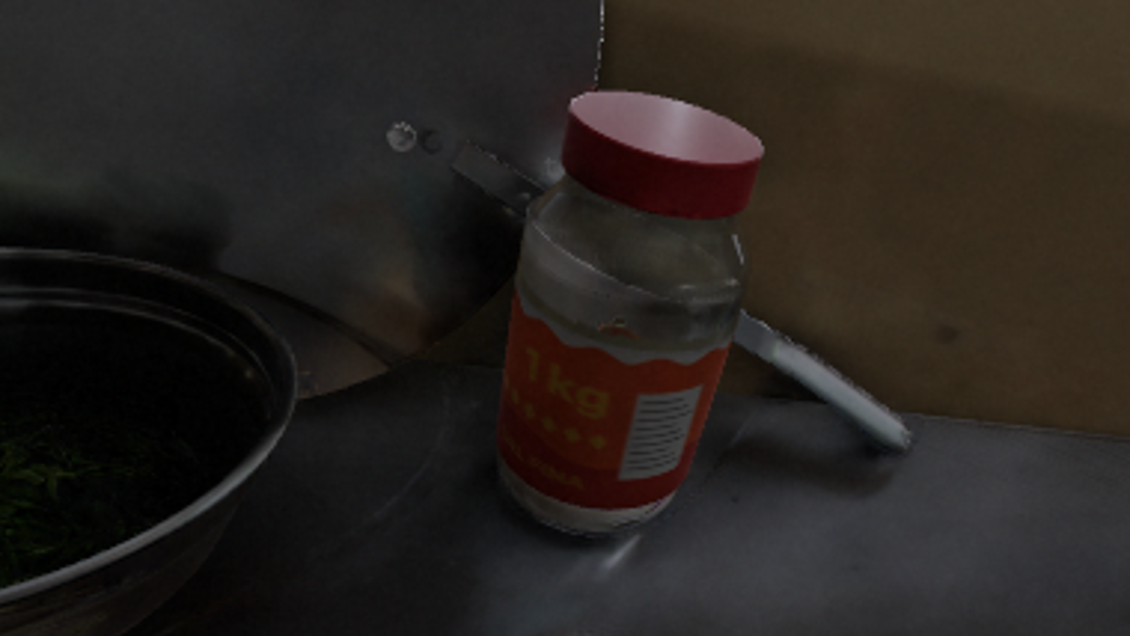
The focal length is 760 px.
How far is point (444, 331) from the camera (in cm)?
36.8
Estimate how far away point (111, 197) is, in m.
0.318
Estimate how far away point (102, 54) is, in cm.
29.8
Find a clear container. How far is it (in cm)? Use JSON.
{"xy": [584, 378], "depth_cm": 29.4}
